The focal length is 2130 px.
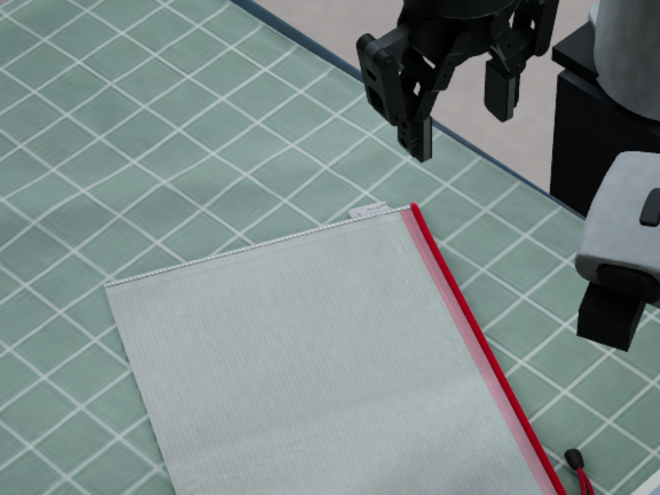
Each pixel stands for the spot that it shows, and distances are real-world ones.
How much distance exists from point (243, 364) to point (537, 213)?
0.858 feet

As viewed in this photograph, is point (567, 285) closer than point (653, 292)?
No

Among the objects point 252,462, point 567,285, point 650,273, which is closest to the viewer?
point 650,273

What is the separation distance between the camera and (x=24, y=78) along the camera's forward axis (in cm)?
171.0

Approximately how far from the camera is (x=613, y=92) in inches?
65.48

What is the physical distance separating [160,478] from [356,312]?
7.69 inches

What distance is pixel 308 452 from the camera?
1.433m

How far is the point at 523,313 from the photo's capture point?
152.0 centimetres

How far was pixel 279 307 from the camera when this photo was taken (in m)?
1.525

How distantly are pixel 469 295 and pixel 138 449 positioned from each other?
0.268m

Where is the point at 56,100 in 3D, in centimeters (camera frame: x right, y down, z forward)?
(-21.6, -11.7, 169.0)

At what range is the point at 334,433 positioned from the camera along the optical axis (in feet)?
4.734

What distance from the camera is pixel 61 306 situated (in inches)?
60.45

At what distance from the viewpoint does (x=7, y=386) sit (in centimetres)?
148.4

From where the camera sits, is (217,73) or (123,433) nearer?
(123,433)

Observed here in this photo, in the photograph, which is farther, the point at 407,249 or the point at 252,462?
the point at 407,249

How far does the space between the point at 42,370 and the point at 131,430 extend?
0.280 feet

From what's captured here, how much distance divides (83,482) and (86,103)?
1.241ft

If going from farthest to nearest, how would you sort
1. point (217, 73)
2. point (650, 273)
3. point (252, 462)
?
point (217, 73), point (252, 462), point (650, 273)

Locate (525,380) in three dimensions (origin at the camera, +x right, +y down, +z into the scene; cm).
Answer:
(13.6, 9.3, 147.6)

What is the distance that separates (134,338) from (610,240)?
614 millimetres

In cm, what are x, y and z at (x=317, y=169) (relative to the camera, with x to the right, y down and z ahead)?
(-0.9, -6.0, 162.8)

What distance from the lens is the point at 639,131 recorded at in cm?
166.2
